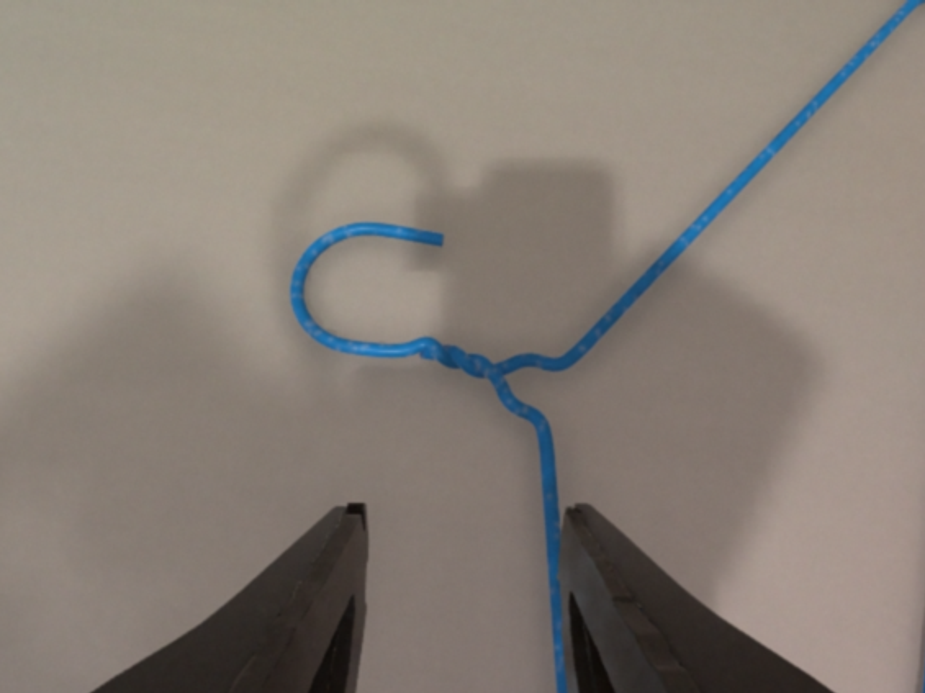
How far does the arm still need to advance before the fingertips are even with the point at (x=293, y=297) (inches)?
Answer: About 3.7in.
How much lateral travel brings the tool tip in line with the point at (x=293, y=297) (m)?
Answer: 0.053m to the left.
